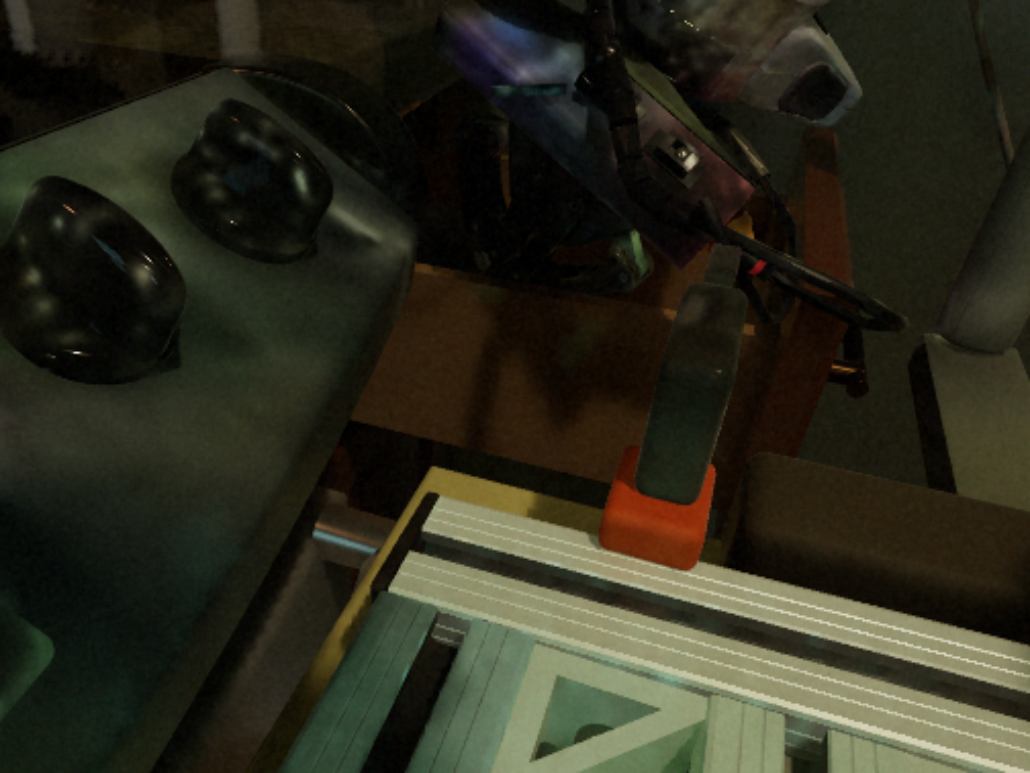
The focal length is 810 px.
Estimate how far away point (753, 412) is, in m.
0.380
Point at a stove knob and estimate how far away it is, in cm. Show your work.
Position in the image: (231, 154)
Edges: (192, 144), (318, 229)
Size in pixels = sqrt((318 - 192)**2 + (229 - 144)**2) = 152 px
True size ~ 4.7 cm
Depth = focal length * true size / size in pixels = 810 * 4.7 / 152 = 25.0 cm
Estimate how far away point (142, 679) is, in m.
0.161
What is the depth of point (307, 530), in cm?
40.2
